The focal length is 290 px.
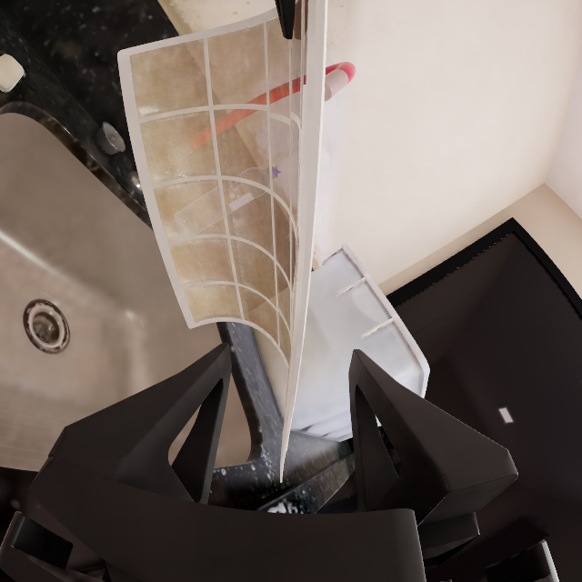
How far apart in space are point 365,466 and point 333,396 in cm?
42.7

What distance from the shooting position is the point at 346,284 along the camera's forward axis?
1.955 feet

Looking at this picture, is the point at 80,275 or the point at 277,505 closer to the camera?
the point at 277,505

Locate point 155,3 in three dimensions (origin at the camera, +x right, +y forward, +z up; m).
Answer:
(-0.198, 0.234, 0.420)

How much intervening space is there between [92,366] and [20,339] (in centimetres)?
14.1

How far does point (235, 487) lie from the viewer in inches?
10.14

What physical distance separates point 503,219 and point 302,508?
1.490 metres

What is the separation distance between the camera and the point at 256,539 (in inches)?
1.24

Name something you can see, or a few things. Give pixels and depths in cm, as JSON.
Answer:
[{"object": "grey drain strainer", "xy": [108, 136], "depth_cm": 35.6}]

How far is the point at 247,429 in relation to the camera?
1.361 feet

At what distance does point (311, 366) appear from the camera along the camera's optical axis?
537 millimetres

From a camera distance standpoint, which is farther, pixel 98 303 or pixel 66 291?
pixel 98 303

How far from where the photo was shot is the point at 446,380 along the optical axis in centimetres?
96.2

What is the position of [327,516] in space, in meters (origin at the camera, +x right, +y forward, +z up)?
(0.006, 0.034, -0.034)

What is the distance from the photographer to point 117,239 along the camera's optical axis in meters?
0.427

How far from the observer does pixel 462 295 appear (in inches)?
42.50

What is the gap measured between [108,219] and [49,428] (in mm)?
323

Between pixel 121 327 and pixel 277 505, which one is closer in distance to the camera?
pixel 277 505
